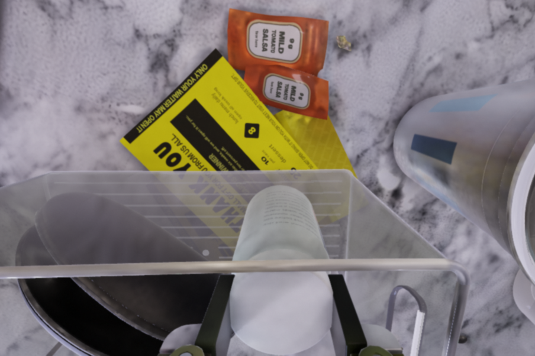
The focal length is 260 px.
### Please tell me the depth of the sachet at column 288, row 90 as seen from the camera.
18.5 cm

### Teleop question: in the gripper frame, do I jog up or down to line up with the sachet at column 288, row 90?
up

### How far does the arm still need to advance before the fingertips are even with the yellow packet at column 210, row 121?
9.0 cm

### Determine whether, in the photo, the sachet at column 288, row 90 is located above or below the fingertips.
above

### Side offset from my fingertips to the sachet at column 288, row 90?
0.5 cm right

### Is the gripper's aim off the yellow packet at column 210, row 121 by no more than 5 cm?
no

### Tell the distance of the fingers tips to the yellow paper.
11.4 cm

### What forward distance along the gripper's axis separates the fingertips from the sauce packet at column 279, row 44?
8.8 cm

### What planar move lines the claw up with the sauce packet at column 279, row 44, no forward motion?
0.1 cm left, 12.7 cm up

